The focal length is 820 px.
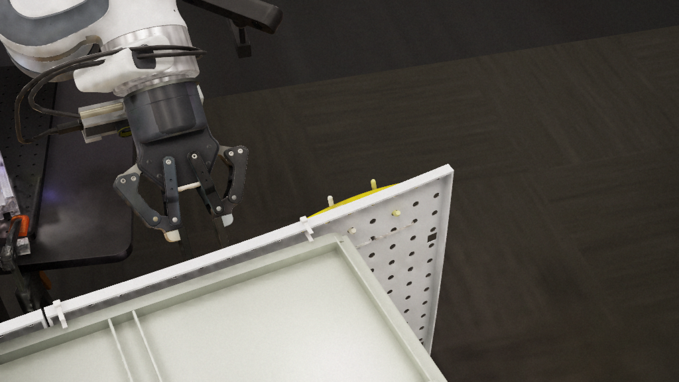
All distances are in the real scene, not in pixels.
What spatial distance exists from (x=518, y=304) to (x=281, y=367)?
1554mm

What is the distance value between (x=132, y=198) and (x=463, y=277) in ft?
5.004

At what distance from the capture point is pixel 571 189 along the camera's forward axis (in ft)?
8.040

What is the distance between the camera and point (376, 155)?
256.1 cm

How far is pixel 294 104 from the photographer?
2.745 m

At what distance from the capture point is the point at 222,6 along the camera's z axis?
1.124 meters

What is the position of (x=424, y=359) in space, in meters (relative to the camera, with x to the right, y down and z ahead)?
(0.070, 0.139, 0.681)

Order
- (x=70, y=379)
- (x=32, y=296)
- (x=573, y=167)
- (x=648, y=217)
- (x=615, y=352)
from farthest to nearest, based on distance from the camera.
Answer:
(x=573, y=167), (x=648, y=217), (x=615, y=352), (x=32, y=296), (x=70, y=379)

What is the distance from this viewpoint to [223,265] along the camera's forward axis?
2.495 ft

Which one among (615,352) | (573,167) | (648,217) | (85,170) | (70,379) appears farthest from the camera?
(573,167)

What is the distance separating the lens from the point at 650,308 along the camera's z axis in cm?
213.2

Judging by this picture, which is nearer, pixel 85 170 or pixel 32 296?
pixel 32 296

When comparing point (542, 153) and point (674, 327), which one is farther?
point (542, 153)

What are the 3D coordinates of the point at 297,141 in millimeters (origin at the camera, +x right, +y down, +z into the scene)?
(-133, -156, 2609)

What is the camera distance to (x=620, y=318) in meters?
2.110

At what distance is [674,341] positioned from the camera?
205.7 centimetres

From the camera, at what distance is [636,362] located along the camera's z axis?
2014mm

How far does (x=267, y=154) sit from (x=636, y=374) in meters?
1.233

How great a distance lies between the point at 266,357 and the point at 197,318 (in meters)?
0.074

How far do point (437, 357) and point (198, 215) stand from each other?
0.809 meters

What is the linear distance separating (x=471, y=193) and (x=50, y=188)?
1.368 meters

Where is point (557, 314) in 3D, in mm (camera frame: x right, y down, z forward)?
(561, 318, 2119)
